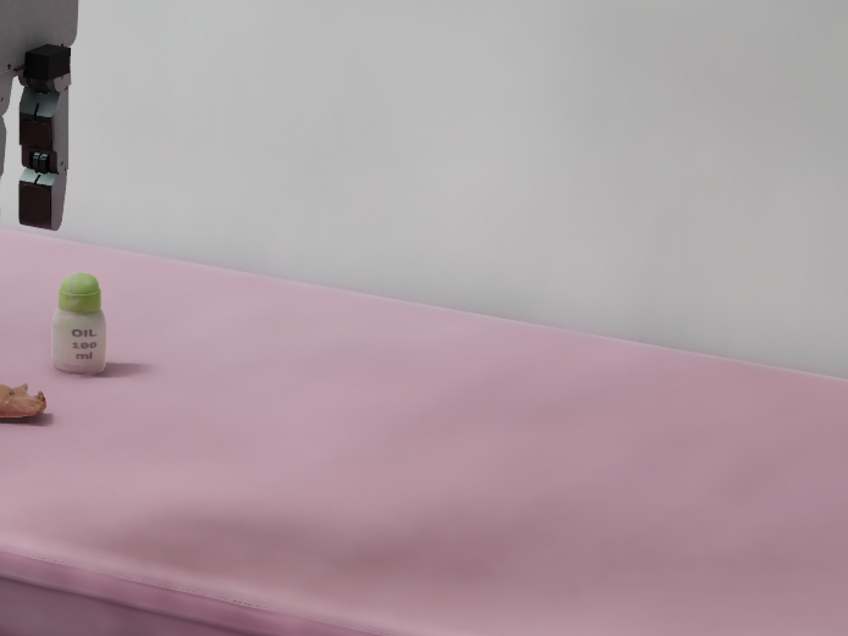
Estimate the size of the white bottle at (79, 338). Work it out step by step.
Actual size: about 6.3 cm
Opposite edges: (79, 312), (79, 374)
Size in the image = 374 - 312 = 62 px
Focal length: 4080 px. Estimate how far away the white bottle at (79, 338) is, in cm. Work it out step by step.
Depth = focal length * actual size / size in the image = 4080 * 6.3 / 62 = 414.6 cm
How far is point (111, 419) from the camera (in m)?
3.898
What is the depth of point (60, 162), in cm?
357.7
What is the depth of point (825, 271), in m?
4.067
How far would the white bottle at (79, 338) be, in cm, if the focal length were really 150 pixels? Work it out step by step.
Depth = focal length * actual size / size in the image = 150 * 6.3 / 62 = 15.2 cm
